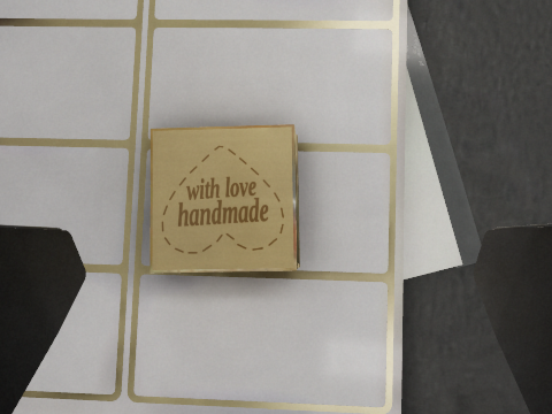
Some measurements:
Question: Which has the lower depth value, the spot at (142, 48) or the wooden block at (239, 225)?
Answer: The nearer one is the wooden block at (239, 225).

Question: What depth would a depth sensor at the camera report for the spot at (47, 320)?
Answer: Maybe 0.081 m.

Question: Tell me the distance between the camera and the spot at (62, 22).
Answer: The depth is 0.205 m.

